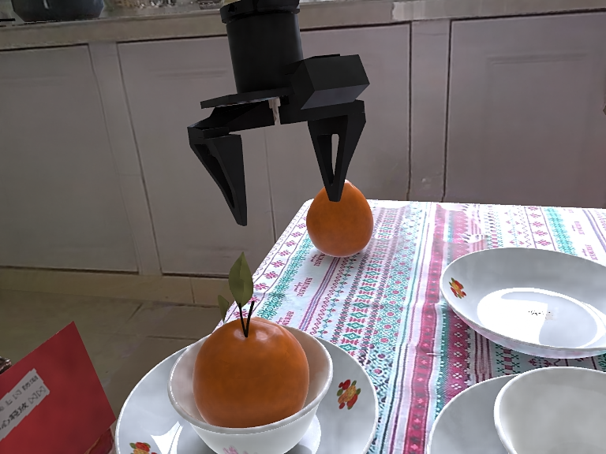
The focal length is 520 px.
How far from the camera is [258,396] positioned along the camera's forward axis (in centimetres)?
31.3

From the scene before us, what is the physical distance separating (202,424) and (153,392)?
98 millimetres

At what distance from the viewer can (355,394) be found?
37.9 cm

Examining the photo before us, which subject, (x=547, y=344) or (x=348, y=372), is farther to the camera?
(x=547, y=344)

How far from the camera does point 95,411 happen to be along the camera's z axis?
90.9 centimetres

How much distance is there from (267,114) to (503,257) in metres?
0.30

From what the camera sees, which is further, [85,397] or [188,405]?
[85,397]

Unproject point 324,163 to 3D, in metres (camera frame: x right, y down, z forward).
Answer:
(0.019, -0.057, 0.465)

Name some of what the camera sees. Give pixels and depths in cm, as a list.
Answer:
- white round plate (508, 302): 50.7 cm
- orange fruit (323, 228): 59.3 cm

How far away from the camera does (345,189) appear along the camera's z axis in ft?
1.95

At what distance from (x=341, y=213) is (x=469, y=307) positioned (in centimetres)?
17.3

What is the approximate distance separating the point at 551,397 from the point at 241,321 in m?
0.20

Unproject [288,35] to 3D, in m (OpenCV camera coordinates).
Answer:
(-0.011, -0.144, 0.391)

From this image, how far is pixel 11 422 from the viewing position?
2.546 ft

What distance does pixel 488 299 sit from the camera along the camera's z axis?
518 mm

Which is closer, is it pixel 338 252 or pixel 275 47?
pixel 275 47

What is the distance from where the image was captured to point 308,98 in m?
0.33

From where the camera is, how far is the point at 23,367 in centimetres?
80.6
